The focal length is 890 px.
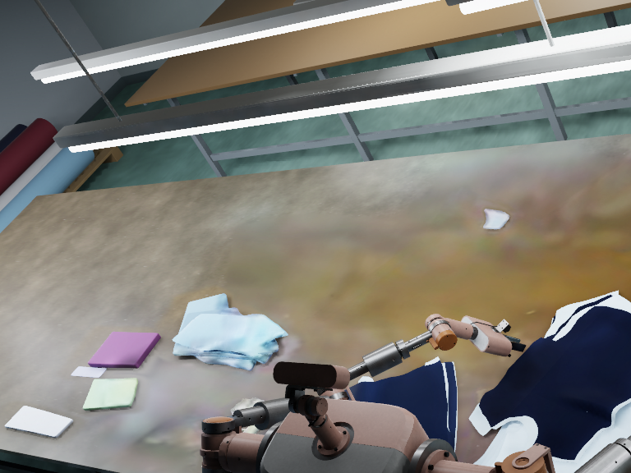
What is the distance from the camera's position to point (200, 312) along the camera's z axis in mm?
3406

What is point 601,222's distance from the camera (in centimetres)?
276.9

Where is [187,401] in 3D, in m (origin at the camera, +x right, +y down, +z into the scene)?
(-0.436, 0.562, 3.070)

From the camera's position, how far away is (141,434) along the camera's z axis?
304.7 cm

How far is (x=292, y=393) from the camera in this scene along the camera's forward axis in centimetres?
169.2

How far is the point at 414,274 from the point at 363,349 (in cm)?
34.0

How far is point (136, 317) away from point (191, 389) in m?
0.663

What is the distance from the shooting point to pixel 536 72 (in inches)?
59.68

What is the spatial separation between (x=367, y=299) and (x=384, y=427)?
134.3cm

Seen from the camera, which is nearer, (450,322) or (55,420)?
(450,322)

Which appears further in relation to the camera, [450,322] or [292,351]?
[292,351]

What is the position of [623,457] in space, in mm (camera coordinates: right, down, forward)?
(569, 410, 1638)

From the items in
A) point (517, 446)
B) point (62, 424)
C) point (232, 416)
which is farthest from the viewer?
point (62, 424)

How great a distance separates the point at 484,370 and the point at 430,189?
101.7 cm

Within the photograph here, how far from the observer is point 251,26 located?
2697mm

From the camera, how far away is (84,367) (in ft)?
11.655

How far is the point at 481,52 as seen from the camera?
1599 millimetres
